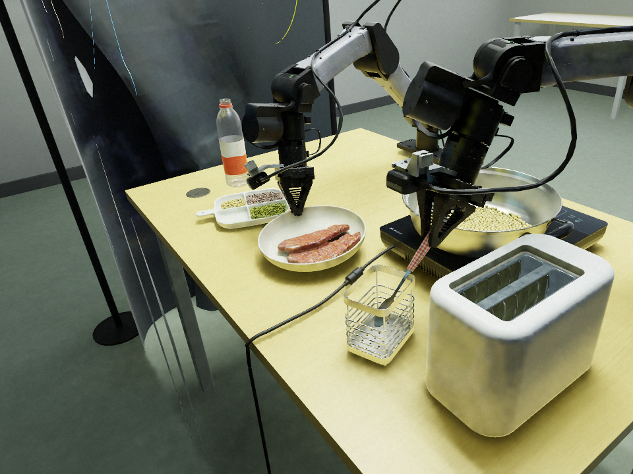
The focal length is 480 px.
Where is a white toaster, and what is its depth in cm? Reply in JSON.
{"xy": [506, 347], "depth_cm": 49.4}
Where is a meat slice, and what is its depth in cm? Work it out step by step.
Location: (333, 232)
Endpoints: (278, 250), (349, 228)
Apparent size = √((349 − 278)² + (250 − 228)²) = 74 px
Actual size ≈ 14.6 cm
Depth = focal length × actual size / apparent size = 480 × 14.6 / 74 = 94.7 cm
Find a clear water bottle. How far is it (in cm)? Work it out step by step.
Location: (229, 142)
Endpoints: (224, 98), (239, 187)
Apparent size = √((239 − 224)² + (187 − 98)²) = 90 px
Actual size ≈ 22.5 cm
Depth = focal length × actual size / apparent size = 480 × 22.5 / 90 = 120.0 cm
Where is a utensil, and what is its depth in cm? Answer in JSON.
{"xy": [388, 302], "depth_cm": 68.7}
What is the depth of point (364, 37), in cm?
101.7
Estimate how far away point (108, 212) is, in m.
1.634
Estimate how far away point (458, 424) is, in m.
0.591
